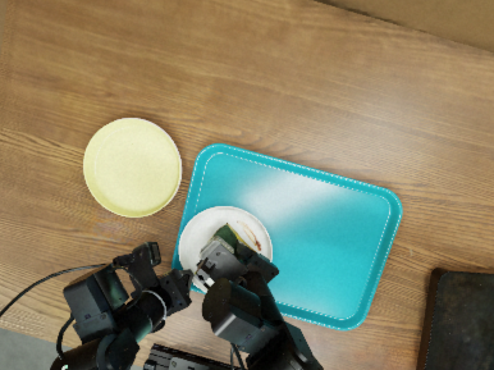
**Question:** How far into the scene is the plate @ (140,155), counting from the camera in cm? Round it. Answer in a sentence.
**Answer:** The plate @ (140,155) appears at a camera distance of 57 cm.

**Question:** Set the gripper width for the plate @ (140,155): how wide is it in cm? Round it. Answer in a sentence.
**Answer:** The physical width of the plate @ (140,155) comes out to 18 cm.

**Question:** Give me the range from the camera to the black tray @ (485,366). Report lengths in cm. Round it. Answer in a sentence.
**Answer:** The camera sees the black tray @ (485,366) at a depth of 62 cm.

